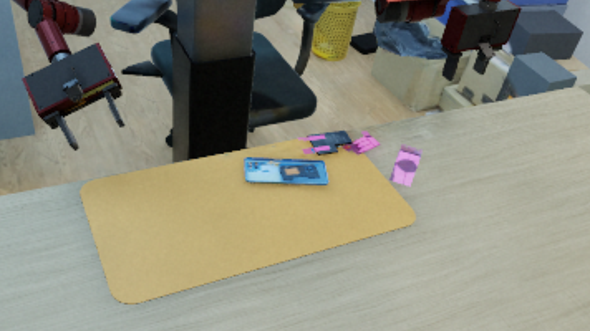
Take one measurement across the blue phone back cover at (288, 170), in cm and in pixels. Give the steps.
Actual span ≈ 16.2 cm
Edges: (245, 169), (326, 172)
Span in pixels = √((326 − 245)² + (172 − 169)²) = 81 px
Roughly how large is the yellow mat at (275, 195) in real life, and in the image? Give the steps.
Actual span ≈ 56.9 cm
Edges: (96, 247), (376, 167)
Span in pixels = √((376 − 96)² + (247 − 167)²) = 291 px
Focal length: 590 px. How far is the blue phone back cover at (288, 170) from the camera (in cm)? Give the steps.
Distance from the camera = focal length × actual span / span in pixels = 590 × 16.2 / 81 = 118.0 cm
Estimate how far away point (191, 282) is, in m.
0.93
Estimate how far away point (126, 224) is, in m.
1.01
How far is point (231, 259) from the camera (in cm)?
97.7
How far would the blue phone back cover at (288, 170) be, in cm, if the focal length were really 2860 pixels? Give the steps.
Distance from the camera = focal length × actual span / span in pixels = 2860 × 16.2 / 81 = 572.0 cm
